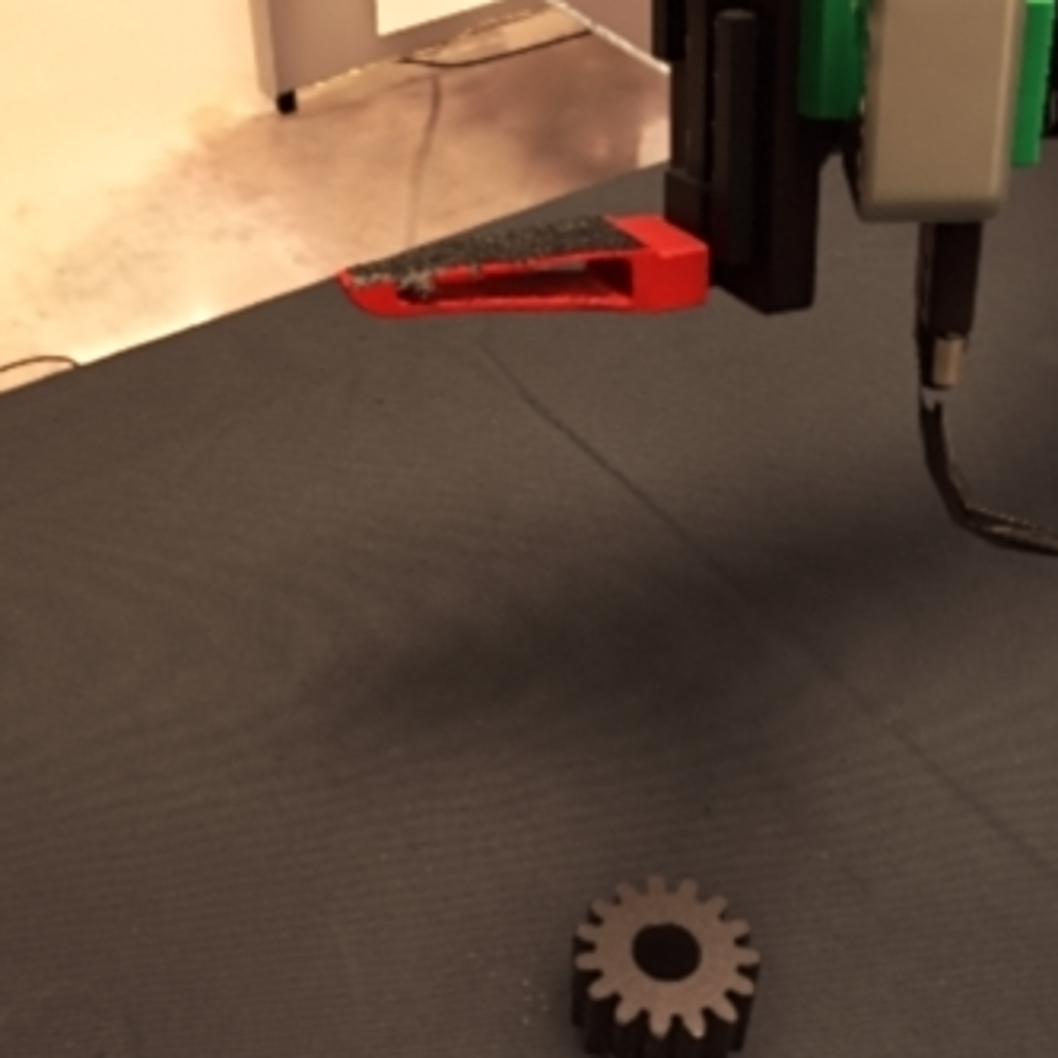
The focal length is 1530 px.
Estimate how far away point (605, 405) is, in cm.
52.9
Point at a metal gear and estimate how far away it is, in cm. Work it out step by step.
Pixel: (633, 989)
Edge pixels: (572, 969), (755, 1000)
Apparent size = √((755 - 572)² + (1000 - 969)²) = 186 px
True size ≈ 4.0 cm
Depth = focal length · true size / apparent size = 1530 · 4.0 / 186 = 32.9 cm
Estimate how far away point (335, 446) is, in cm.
51.9
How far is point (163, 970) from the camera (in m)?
0.375
